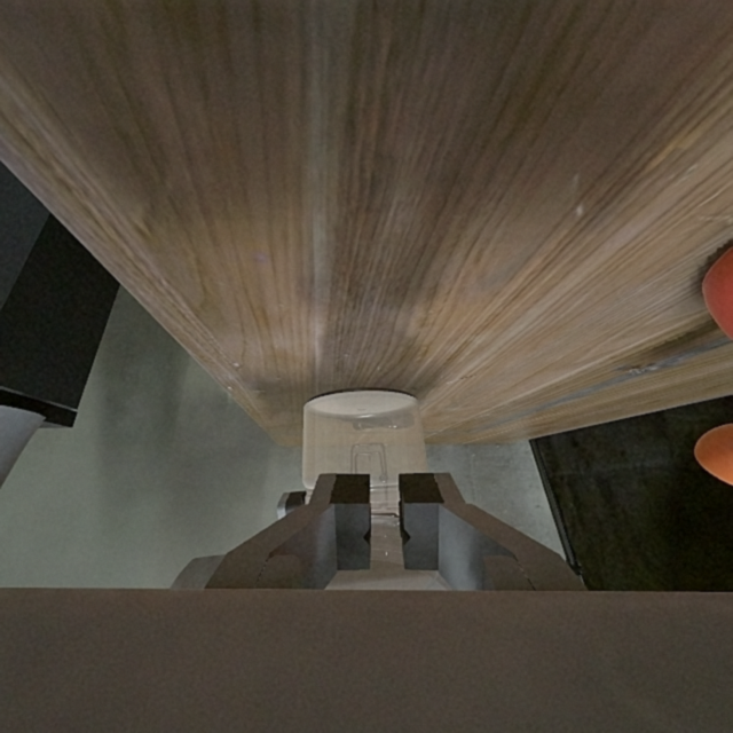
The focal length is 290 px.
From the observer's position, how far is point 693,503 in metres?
0.517

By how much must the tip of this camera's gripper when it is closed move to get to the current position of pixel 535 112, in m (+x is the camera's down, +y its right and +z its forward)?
(-0.120, 0.049, 0.005)

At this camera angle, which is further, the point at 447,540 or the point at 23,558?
the point at 23,558

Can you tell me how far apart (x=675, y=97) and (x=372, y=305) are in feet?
0.471

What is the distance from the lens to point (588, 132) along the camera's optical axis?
0.100 meters

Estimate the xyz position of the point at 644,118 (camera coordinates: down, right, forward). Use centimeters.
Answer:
(-8.2, 9.2, 9.7)

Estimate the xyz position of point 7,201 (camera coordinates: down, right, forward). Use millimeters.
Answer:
(-207, -450, 367)

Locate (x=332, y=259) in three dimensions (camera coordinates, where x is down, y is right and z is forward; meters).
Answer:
(-0.056, -0.018, 0.152)

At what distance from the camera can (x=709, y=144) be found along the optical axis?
0.105 meters

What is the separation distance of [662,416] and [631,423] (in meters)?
0.061

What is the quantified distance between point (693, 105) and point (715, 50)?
15 mm

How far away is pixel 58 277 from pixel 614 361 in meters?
0.671

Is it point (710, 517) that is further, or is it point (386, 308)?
point (710, 517)

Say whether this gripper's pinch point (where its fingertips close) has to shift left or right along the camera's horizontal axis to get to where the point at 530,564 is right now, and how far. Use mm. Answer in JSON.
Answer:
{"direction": "right", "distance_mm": 22}

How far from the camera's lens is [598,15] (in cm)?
7.5

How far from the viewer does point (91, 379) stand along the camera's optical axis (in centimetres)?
83.4

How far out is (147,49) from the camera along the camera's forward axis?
7.8 cm

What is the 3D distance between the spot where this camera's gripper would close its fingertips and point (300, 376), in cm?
23.8

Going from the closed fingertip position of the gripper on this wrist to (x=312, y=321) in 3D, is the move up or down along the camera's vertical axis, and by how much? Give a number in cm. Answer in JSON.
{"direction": "up", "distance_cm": 7.1}

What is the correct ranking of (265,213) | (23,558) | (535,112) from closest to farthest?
(535,112) < (265,213) < (23,558)

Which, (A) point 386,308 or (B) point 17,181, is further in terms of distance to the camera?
(B) point 17,181

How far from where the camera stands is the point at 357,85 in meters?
0.086

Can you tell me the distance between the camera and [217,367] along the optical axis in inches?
11.10

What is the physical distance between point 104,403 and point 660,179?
1114 millimetres

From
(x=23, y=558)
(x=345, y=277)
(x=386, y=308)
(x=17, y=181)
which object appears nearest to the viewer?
(x=345, y=277)

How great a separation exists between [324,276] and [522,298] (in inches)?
5.04

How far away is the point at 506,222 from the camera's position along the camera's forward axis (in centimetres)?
13.4
